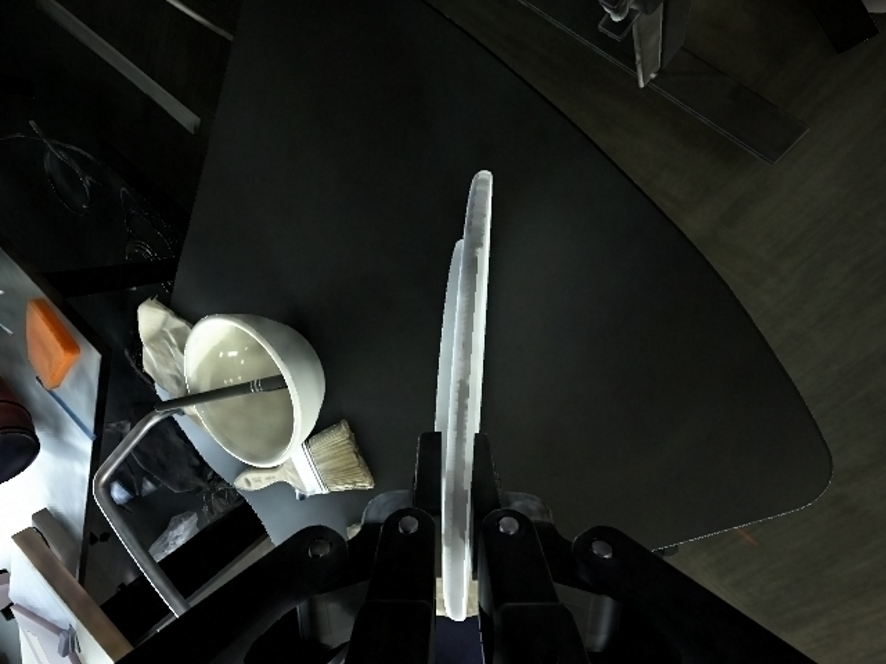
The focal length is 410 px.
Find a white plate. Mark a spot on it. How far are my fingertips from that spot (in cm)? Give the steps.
Where the fingertips would meet: at (453, 458), depth ≈ 13.6 cm
White plate: at (460, 317), depth ≈ 11.1 cm
Ahead = object depth − fingertip depth = 11.1 − 13.6 = -2.5 cm
Right of the fingertips ≈ 0.1 cm
Down from the fingertips ≈ -4.6 cm
Total distance = √(ahead² + right² + down²) = √((-2.5)² + 0.1² + (-4.6)²) = 5.2 cm
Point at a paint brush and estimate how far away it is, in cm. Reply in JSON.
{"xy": [328, 455], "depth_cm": 38.1}
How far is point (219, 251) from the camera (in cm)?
39.3
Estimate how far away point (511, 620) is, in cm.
6.5
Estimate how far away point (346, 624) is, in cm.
8.6
